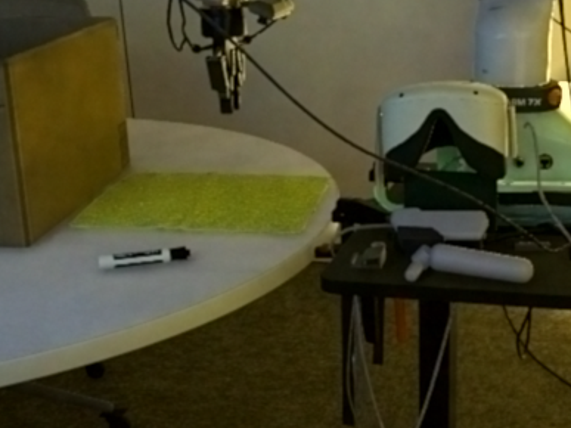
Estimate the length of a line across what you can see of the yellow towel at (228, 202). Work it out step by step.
Real span: about 36.9 cm
Edge pixels: (95, 198), (318, 205)
Span in pixels = sqrt((318 - 95)^2 + (205 - 198)^2) = 223 px
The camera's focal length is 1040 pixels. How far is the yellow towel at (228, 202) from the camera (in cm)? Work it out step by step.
Distance = focal length * real span / span in pixels = 1040 * 36.9 / 223 = 172.1 cm
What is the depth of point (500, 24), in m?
1.434
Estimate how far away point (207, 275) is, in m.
1.387
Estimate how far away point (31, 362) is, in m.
1.157
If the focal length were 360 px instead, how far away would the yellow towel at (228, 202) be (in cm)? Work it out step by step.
Distance = focal length * real span / span in pixels = 360 * 36.9 / 223 = 59.6 cm
